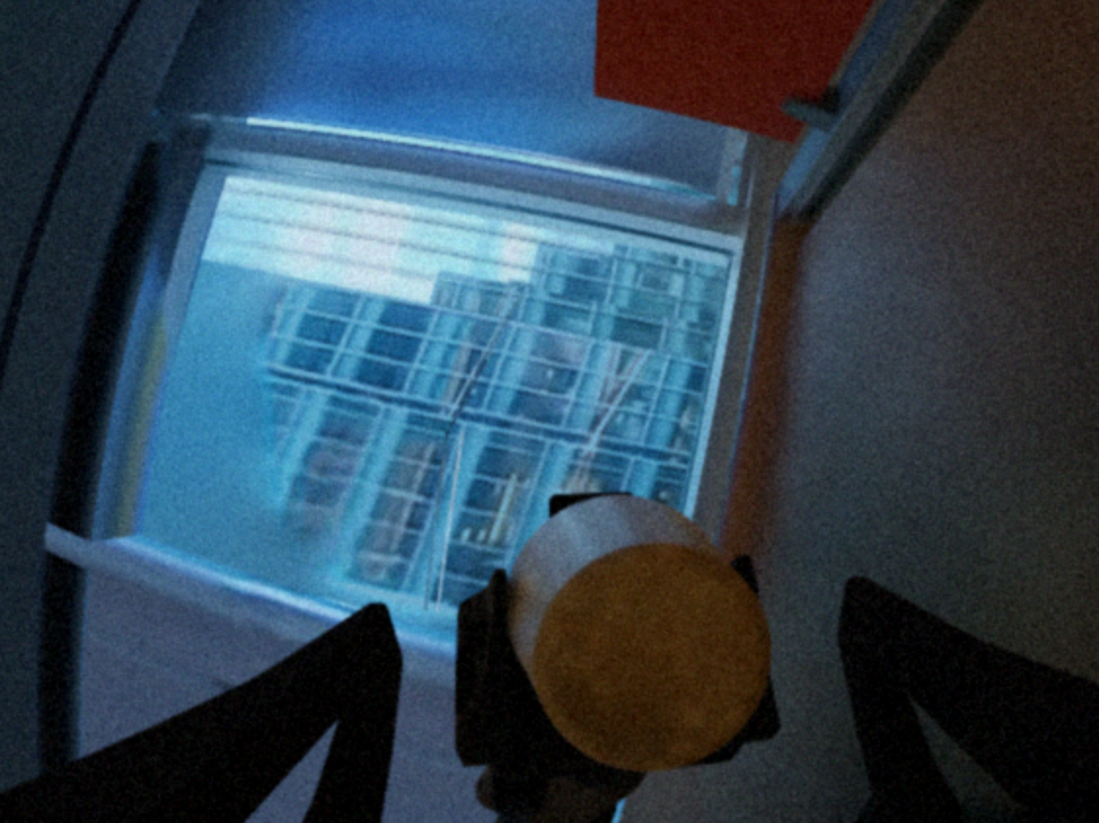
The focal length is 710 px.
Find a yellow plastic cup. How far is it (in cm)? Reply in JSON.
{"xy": [628, 606], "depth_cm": 15.0}
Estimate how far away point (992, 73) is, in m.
0.504
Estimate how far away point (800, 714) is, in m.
0.657
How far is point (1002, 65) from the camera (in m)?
0.486
